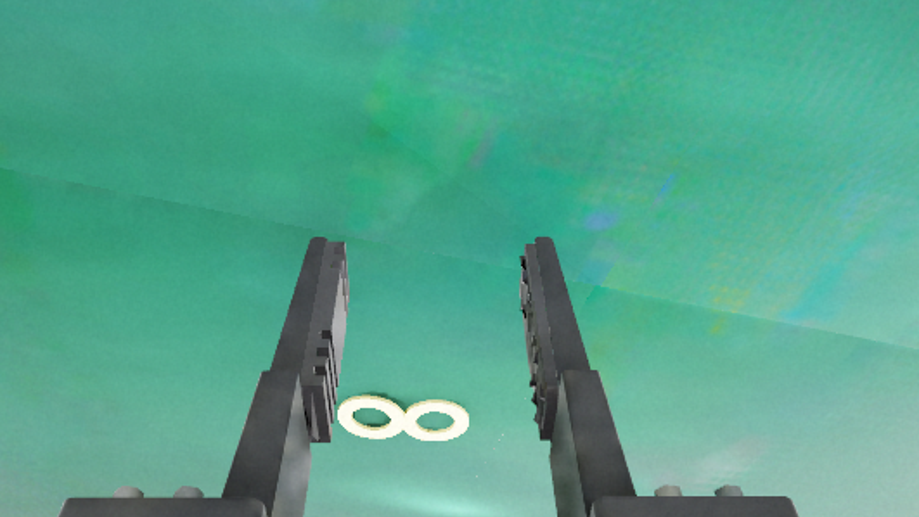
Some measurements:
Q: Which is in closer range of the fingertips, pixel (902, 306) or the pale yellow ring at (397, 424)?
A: the pale yellow ring at (397, 424)
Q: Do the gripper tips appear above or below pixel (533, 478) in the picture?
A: above
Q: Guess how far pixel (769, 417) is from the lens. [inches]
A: 10.3 in
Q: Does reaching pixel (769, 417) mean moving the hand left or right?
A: right
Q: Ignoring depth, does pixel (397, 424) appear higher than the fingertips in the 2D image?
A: no
